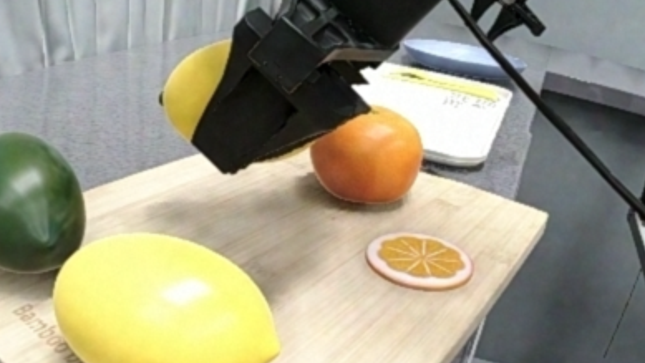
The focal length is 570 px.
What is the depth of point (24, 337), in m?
0.20
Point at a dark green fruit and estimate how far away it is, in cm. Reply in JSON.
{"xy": [35, 212], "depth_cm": 21.2}
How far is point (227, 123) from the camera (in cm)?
24.1
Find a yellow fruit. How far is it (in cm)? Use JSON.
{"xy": [123, 320], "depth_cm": 15.9}
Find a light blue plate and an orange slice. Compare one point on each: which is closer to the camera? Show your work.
Light blue plate: at (431, 48), depth ≈ 103.8 cm
Orange slice: at (402, 254), depth ≈ 29.6 cm
Comparison: 29.6 < 103.8
Closer: orange slice
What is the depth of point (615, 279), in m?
1.29
